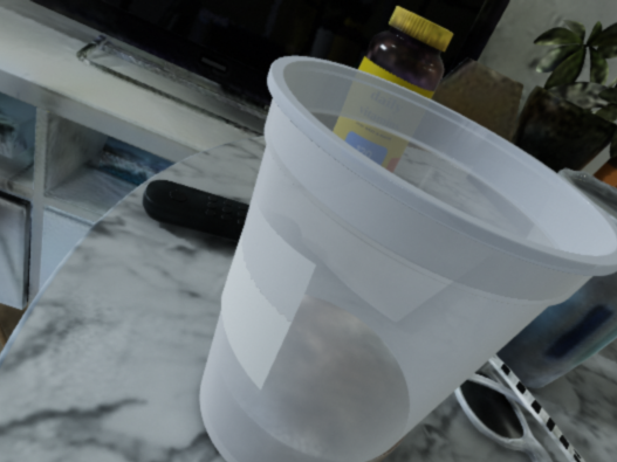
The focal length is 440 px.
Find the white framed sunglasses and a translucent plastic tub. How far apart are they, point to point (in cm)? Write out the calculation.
White framed sunglasses: pixel (508, 425), depth ≈ 25.6 cm
Translucent plastic tub: pixel (385, 191), depth ≈ 8.9 cm
Offset across the image ≈ 14.4 cm
Depth offset = 25.6 - 8.9 = 16.7 cm
Total distance = √(offset across the image² + depth offset²) = √(14.4² + 16.7²) = 22.1 cm
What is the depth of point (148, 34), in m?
0.868
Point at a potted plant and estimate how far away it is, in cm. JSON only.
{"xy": [552, 128], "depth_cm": 82.4}
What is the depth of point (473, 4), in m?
0.829
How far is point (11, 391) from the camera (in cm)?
16.6
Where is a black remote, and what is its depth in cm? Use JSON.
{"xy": [226, 221], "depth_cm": 28.6}
